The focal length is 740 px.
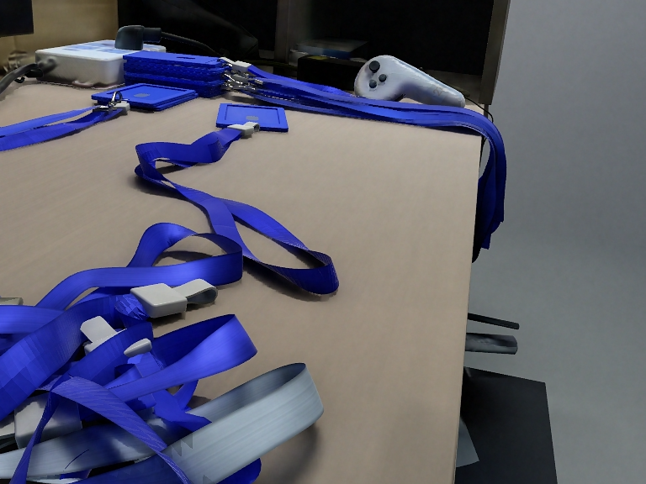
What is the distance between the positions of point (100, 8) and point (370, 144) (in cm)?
52.2

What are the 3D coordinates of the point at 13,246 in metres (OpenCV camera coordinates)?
(-0.160, 0.002, 0.383)

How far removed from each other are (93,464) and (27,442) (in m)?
0.021

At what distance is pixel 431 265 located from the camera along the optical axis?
414mm

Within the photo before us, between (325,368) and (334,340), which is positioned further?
(334,340)

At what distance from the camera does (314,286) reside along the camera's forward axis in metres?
0.358

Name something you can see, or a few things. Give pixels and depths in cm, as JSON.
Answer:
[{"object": "blue lanyard", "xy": [18, 371], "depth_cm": 22.5}, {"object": "blue card holders", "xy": [200, 71], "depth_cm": 83.7}]

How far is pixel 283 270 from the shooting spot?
1.190 ft

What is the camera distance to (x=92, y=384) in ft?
0.746

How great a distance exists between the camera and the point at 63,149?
57.7 cm

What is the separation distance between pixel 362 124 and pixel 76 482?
62.7cm

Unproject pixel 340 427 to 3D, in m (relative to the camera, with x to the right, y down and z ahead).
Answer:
(0.006, 0.065, 0.258)

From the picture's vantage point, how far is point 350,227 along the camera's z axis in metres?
0.462

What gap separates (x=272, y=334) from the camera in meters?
0.318

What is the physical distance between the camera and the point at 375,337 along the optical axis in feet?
1.065

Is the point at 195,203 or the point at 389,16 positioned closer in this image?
the point at 195,203

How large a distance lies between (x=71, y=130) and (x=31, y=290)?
316 millimetres

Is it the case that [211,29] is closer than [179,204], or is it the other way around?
[179,204]
